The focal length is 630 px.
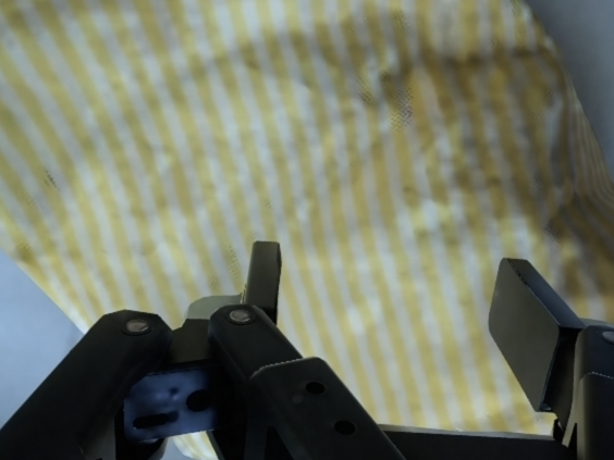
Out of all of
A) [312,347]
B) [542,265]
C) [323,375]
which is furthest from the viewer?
[312,347]

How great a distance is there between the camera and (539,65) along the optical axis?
0.679 feet

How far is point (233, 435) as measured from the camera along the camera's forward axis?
0.123 meters

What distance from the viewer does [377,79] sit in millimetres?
200

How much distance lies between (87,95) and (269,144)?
5.6 cm

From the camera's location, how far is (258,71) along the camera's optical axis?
19.3cm

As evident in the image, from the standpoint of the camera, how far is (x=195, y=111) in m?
0.195

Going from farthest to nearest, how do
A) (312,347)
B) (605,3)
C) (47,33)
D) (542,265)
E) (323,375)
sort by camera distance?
(605,3)
(312,347)
(542,265)
(47,33)
(323,375)

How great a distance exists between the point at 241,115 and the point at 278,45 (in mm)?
24

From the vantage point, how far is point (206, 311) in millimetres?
132

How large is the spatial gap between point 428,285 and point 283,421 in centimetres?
11.7

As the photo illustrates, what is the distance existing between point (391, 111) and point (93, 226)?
0.336 feet

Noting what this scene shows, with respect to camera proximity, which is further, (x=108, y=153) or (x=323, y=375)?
(x=108, y=153)

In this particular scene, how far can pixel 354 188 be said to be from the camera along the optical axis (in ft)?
0.665

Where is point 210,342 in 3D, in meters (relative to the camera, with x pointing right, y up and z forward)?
(-0.018, -0.021, 0.119)

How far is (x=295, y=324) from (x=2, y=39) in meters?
0.125

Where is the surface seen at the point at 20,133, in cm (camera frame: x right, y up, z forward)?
(-8.4, 2.8, 18.1)

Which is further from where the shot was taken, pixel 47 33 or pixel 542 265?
pixel 542 265

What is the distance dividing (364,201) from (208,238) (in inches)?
2.01

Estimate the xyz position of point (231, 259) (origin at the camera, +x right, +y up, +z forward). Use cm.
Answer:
(-2.5, -1.0, 21.0)

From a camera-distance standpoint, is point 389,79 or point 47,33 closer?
point 47,33

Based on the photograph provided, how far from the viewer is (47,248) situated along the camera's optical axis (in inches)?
8.03

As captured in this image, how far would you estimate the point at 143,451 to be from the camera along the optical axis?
4.58 inches
